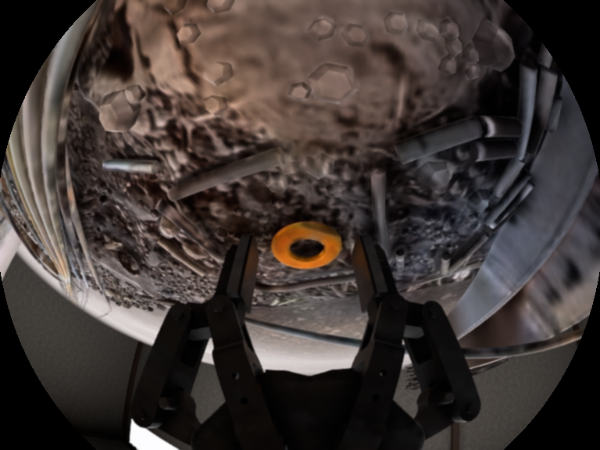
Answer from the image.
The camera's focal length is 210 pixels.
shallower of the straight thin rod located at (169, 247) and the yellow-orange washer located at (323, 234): yellow-orange washer
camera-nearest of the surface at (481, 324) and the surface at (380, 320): surface at (380, 320)
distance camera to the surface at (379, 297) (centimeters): 8.5
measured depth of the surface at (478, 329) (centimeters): 15.7
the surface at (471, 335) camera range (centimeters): 17.3
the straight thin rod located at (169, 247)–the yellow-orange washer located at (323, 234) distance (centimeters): 10.9
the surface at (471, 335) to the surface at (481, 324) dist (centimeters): 3.7
